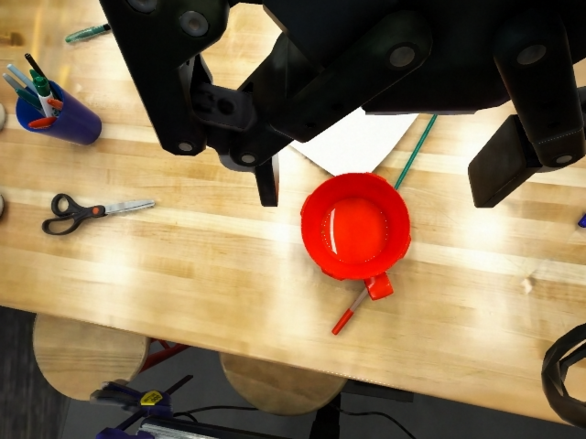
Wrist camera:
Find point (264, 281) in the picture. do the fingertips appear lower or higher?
higher
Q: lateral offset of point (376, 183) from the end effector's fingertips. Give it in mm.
71 mm to the right
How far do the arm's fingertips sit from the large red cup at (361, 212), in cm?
about 36 cm
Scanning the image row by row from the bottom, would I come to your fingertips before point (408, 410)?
no
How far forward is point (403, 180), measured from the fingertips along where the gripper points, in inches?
about 12 in
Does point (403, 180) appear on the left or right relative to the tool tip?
right
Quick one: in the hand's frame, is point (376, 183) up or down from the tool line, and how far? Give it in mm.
157 mm up
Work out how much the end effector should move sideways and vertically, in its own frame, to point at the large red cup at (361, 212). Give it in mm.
60 mm to the right / 143 mm up
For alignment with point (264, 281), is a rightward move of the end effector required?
no
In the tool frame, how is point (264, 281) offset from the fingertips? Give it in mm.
85 mm to the left / 55 mm up / 382 mm forward
